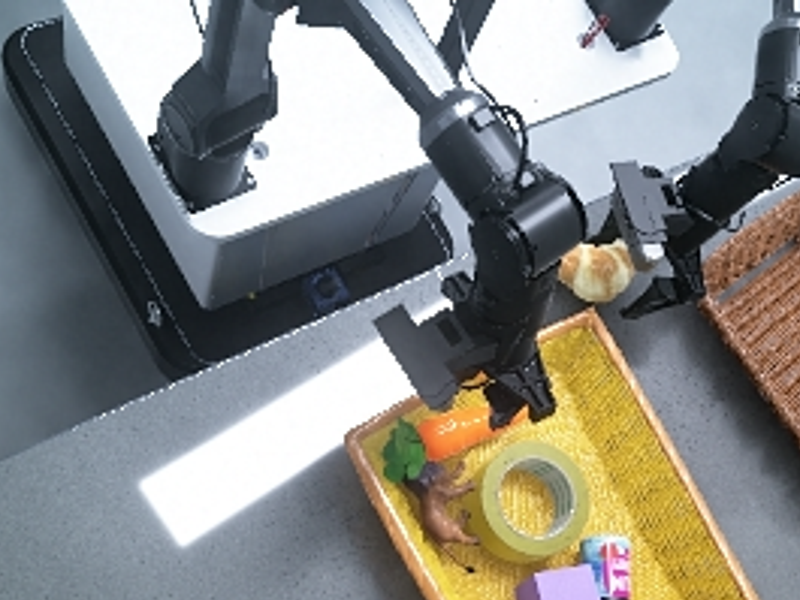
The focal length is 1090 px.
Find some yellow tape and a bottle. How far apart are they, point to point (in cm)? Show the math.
Yellow tape: at (493, 471), depth ≈ 99.8 cm
Bottle: at (608, 556), depth ≈ 101.3 cm
Difference across the image ≈ 13.3 cm
Depth difference = 101.3 - 99.8 = 1.5 cm
Distance = sqrt(difference across the image^2 + depth difference^2) = sqrt(13.3^2 + 1.5^2) = 13.4 cm
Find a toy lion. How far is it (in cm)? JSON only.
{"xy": [439, 532], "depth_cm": 98.3}
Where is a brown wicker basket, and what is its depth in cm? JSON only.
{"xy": [786, 215], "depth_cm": 117.7}
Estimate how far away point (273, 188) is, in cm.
115.6
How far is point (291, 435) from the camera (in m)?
0.999
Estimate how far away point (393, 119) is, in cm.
123.1
